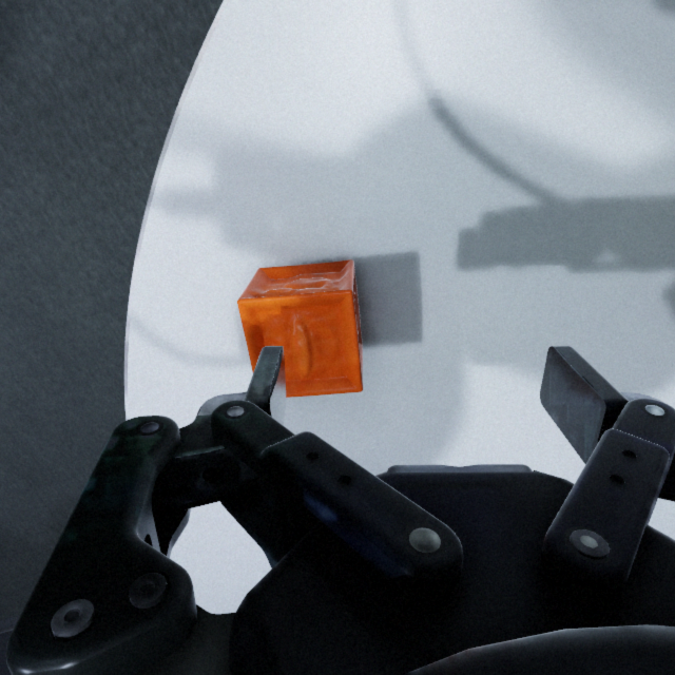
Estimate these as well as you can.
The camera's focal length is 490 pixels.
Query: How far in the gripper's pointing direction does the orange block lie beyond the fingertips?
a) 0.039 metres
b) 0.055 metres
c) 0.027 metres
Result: b) 0.055 metres
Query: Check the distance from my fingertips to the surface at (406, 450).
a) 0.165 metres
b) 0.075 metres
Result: a) 0.165 metres
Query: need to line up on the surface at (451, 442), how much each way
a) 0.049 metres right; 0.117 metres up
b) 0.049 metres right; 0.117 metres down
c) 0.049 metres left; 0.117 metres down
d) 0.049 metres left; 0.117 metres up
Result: b) 0.049 metres right; 0.117 metres down
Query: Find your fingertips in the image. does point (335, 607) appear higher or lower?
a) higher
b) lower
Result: b) lower
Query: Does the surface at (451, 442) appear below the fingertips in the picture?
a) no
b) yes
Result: b) yes
